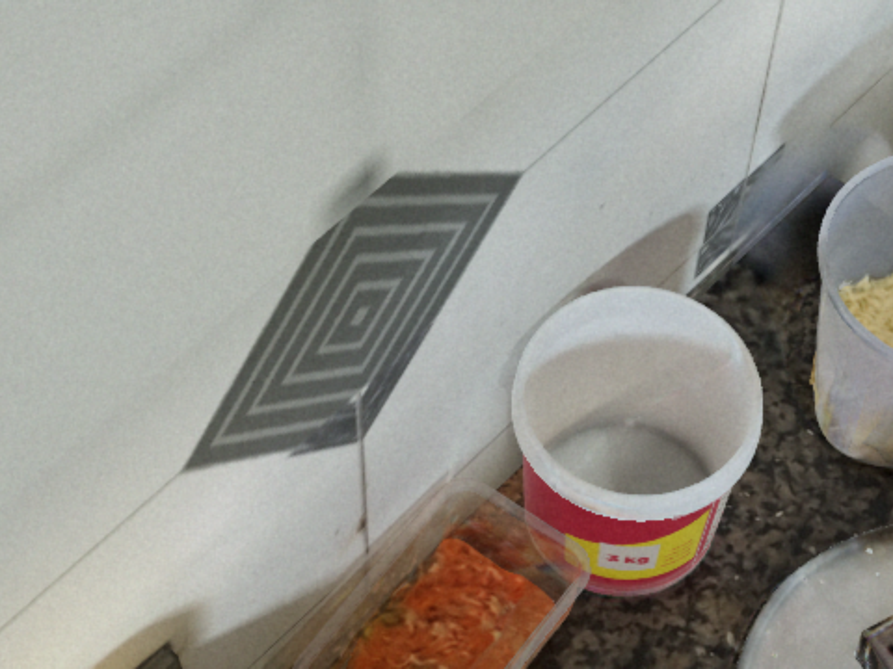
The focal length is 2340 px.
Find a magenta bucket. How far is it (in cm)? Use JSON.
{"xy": [642, 439], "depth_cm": 188.2}
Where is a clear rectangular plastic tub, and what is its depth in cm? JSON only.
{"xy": [512, 539], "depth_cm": 177.7}
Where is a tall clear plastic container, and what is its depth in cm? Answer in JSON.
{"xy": [871, 400], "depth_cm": 177.6}
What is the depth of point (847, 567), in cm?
182.2
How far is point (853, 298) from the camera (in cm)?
189.6
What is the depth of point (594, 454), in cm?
187.3
